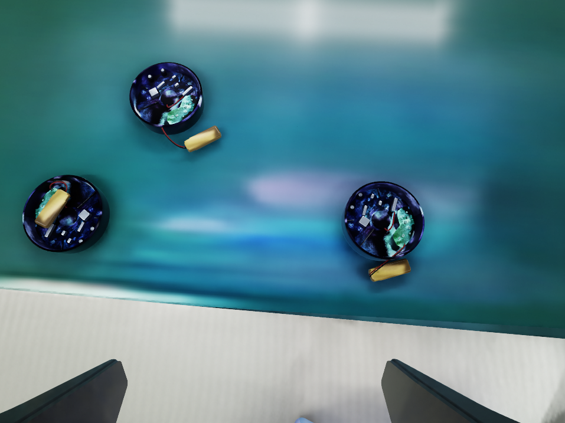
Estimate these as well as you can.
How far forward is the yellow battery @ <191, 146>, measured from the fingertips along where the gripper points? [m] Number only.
0.203
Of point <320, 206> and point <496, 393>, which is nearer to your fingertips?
point <320, 206>
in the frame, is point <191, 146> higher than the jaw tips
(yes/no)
yes
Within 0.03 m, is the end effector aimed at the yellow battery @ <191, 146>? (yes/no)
no
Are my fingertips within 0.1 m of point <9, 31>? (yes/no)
no
